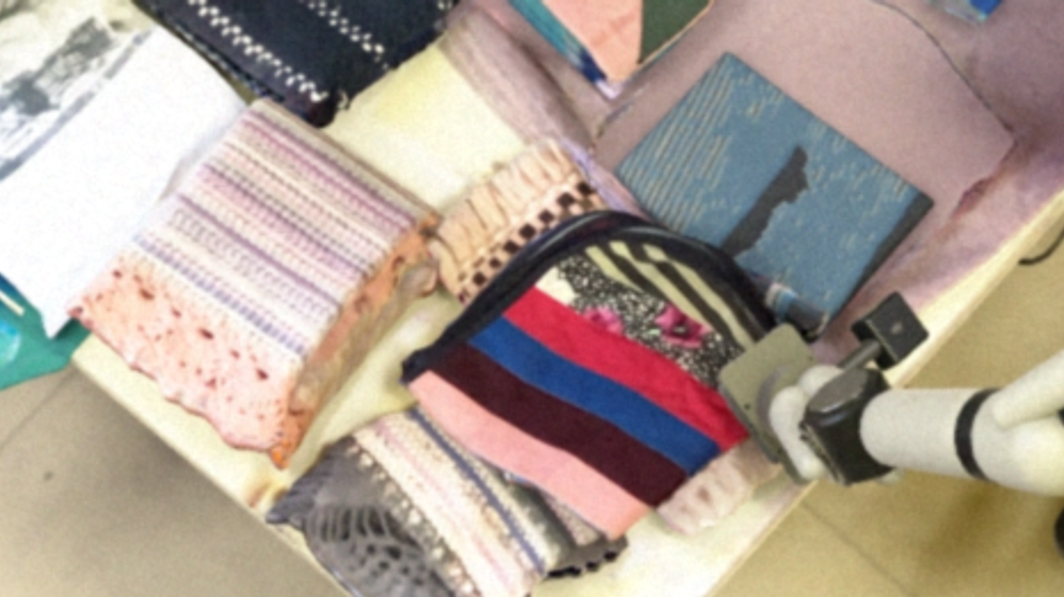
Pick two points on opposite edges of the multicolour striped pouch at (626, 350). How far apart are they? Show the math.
Real span ≈ 23.6 cm
Endpoints: (499, 470), (727, 256)
Span in the image = √((727 - 499)² + (470 - 256)²) = 313 px
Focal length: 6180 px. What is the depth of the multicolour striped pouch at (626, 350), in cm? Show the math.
Depth = focal length × real span / span in the image = 6180 × 23.6 / 313 = 466.0 cm
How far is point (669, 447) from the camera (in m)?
4.477
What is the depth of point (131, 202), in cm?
463.5
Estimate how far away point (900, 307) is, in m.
4.409
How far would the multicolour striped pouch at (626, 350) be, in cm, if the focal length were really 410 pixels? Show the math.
Depth = focal length × real span / span in the image = 410 × 23.6 / 313 = 30.9 cm
